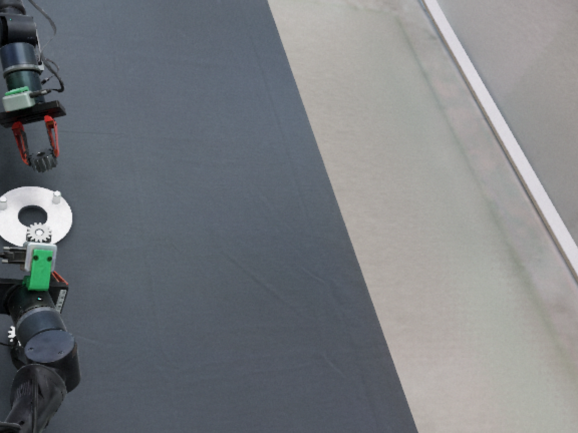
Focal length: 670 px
[request] What's the z-distance of the round metal plate located at (4, 219) from the camera, in feet?
[reply] 4 ft
[request] Say the depth of the gear located at (47, 159). In feet, please.
[reply] 4 ft
[request] Checking: how far is the spot at pixel (398, 265) from my camera right now, in feet?
[reply] 9 ft
[request] The spot at pixel (388, 188) further away than the spot at pixel (157, 297)? Reply YES or NO.
[reply] YES
[request] Under 5.1 ft from the camera, the spot at pixel (4, 186)? Reply YES or NO.
[reply] YES
[request] So how far away from us is the spot at pixel (347, 156) in this picture, in feet?
[reply] 10 ft
[request] How far is the spot at pixel (157, 389) from where the picture was taken, in feet?
[reply] 4 ft
